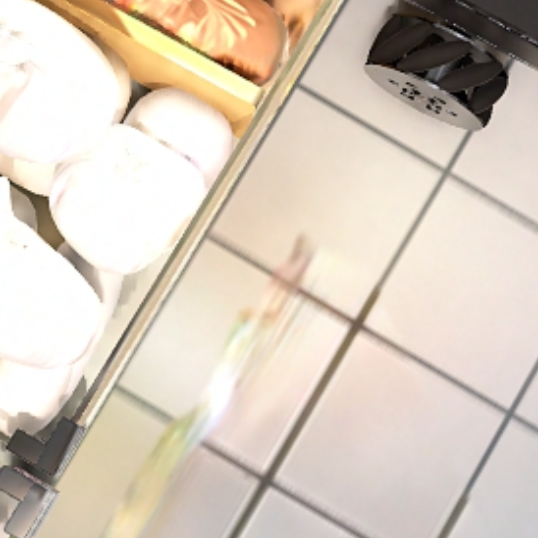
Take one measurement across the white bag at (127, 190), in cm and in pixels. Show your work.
Real size: about 11.0 cm
Edges: (71, 247), (169, 149)
Size in the image = sqrt((169 - 71)^2 + (247 - 149)^2) = 139 px
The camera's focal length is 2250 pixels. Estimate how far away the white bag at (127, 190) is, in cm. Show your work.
Distance = focal length * real size / size in the image = 2250 * 11.0 / 139 = 178.1 cm
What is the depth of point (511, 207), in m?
2.666
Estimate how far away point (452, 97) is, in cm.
251.6
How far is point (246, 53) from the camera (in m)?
1.807
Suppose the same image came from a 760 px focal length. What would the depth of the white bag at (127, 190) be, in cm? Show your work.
Distance = focal length * real size / size in the image = 760 * 11.0 / 139 = 60.1 cm
